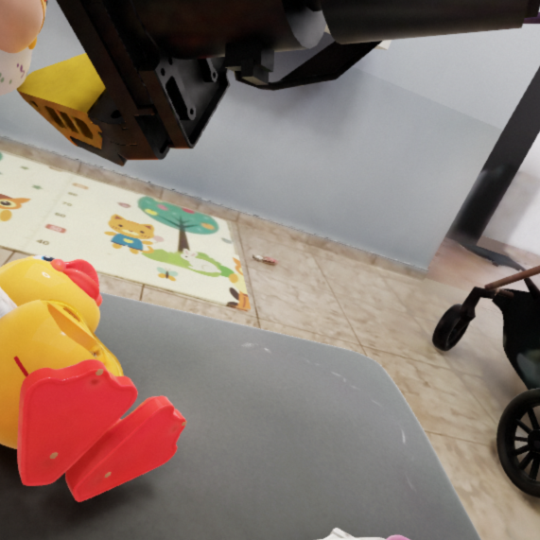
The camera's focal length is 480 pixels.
Input: am i right that the spot at column 239, row 328 is further from camera than the yellow toy duck near column 53, row 383
Output: yes
Input: am i right that the spot at column 189, row 13 is further from camera than the spot at column 291, row 268
Output: no
Input: am i right that the spot at column 182, row 479 is further from camera than the spot at column 521, row 293
Output: no
